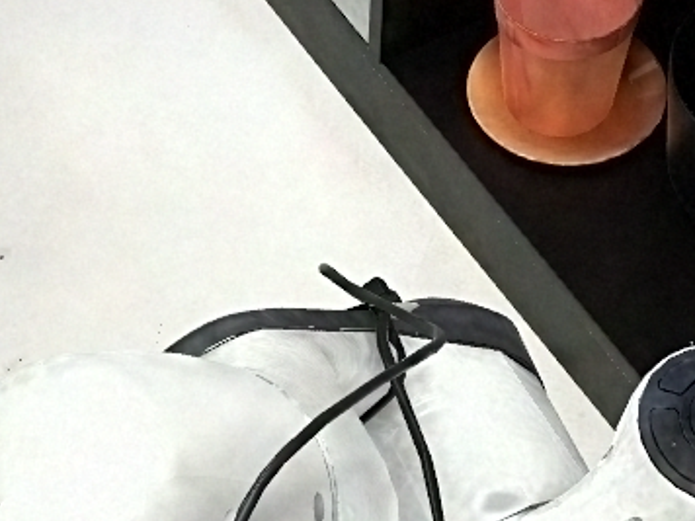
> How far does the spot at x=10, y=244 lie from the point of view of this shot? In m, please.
Looks like 2.34m.
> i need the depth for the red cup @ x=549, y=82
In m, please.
Looks like 2.24m.
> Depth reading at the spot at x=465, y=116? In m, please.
About 2.29m from the camera.
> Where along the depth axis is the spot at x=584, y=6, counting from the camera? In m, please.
Roughly 2.29m.
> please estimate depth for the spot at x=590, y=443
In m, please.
Looks like 2.26m.
